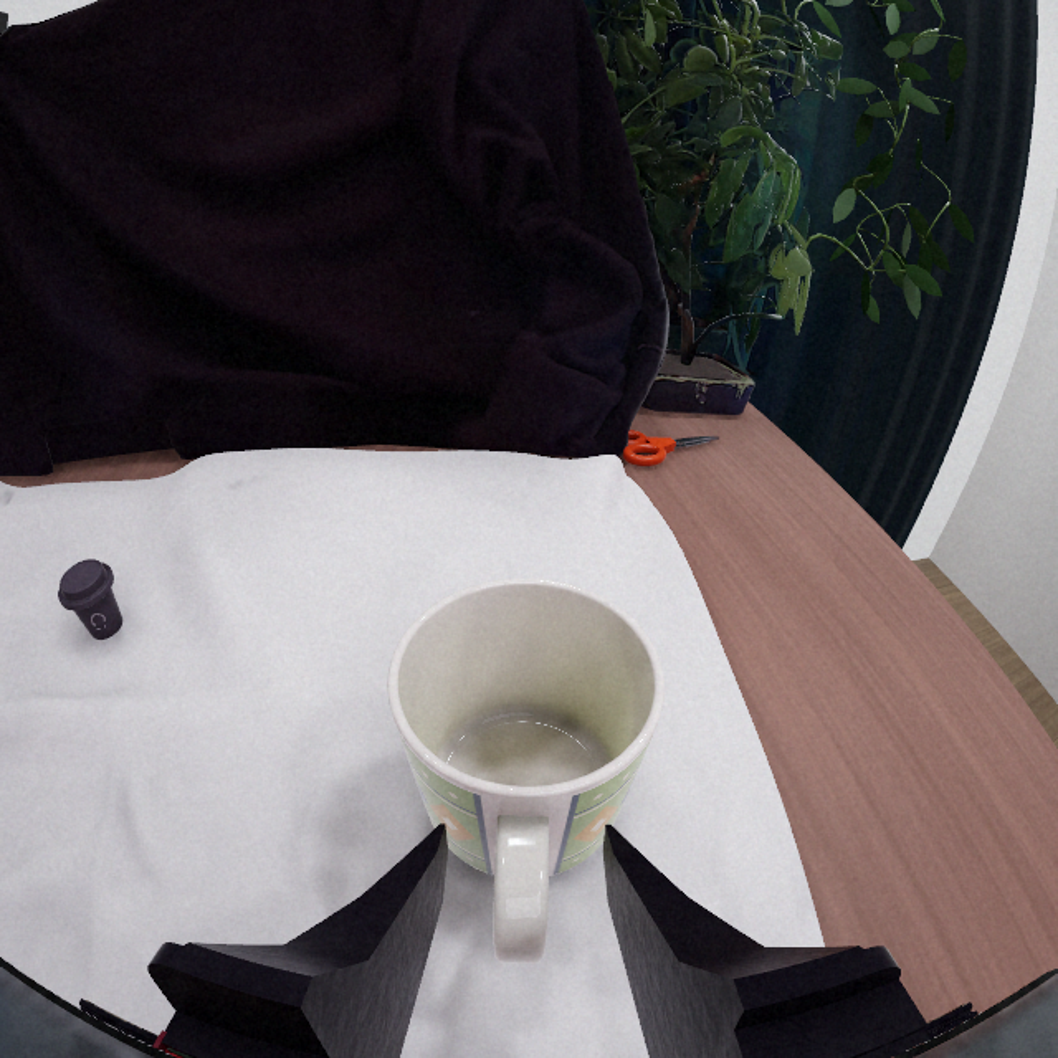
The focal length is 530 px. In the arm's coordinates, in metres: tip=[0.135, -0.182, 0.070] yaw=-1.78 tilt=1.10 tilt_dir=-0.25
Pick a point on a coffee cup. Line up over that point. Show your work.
Coffee cup: at (533, 733)
Spot straight below the gripper: (516, 884)
Offset right in the picture ≈ 0.006 m
Offset up in the picture ≈ 0.071 m
Picture right, in the arm's axes = (cos(yaw), sin(yaw)) = (cos(-1.78), sin(-1.78)) = (-0.208, -0.978)
Picture up, in the arm's axes = (-sin(yaw), cos(yaw)) = (0.978, -0.208)
Move = offset right · picture right + offset up · picture up = 0.006 · (-0.208, -0.978) + 0.071 · (0.978, -0.208) = (0.068, -0.021) m
Goal = tip + move = (0.135, -0.182) + (0.068, -0.021) = (0.203, -0.203) m
Length of the move = √(0.068² + (-0.021)²) = 0.071 m
Already lined up (within 0.02 m)? 0.071 ≥ 0.02, so no
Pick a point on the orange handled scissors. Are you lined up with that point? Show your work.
Orange handled scissors: at (657, 455)
Spot straight below the gripper: (516, 884)
Offset right in the picture ≈ 0.114 m
Offset up in the picture ≈ 0.342 m
Picture right, in the arm's axes = (cos(yaw), sin(yaw)) = (cos(-1.78), sin(-1.78)) = (-0.208, -0.978)
Picture up, in the arm's axes = (-sin(yaw), cos(yaw)) = (0.978, -0.208)
Move = offset right · picture right + offset up · picture up = 0.114 · (-0.208, -0.978) + 0.342 · (0.978, -0.208) = (0.311, -0.183) m
Goal = tip + move = (0.135, -0.182) + (0.311, -0.183) = (0.446, -0.365) m
Length of the move = √(0.311² + (-0.183)²) = 0.361 m
Lined up (within 0.02 m)? 0.361 ≥ 0.02, so no
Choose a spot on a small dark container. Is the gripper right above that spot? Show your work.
Small dark container: at (103, 627)
Spot straight below the gripper: (516, 884)
Offset right in the picture ≈ -0.234 m
Offset up in the picture ≈ 0.103 m
Picture right, in the arm's axes = (cos(yaw), sin(yaw)) = (cos(-1.78), sin(-1.78)) = (-0.208, -0.978)
Picture up, in the arm's axes = (-sin(yaw), cos(yaw)) = (0.978, -0.208)
Move = offset right · picture right + offset up · picture up = -0.234 · (-0.208, -0.978) + 0.103 · (0.978, -0.208) = (0.149, 0.207) m
Goal = tip + move = (0.135, -0.182) + (0.149, 0.207) = (0.284, 0.025) m
Length of the move = √(0.149² + 0.207²) = 0.255 m
Lined up (within 0.02 m)? 0.255 ≥ 0.02, so no
